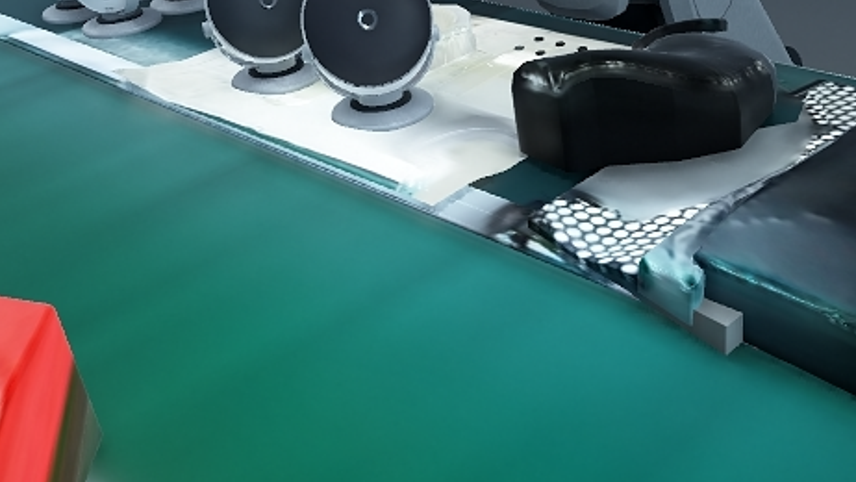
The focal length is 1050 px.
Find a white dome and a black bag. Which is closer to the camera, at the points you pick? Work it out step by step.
White dome: at (378, 34), depth: about 90.6 cm
Black bag: at (580, 106), depth: about 79.2 cm
Comparison: 79.2 < 90.6
Closer to the camera: black bag
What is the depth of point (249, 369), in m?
0.652
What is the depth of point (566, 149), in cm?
80.8
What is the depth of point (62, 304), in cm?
74.5
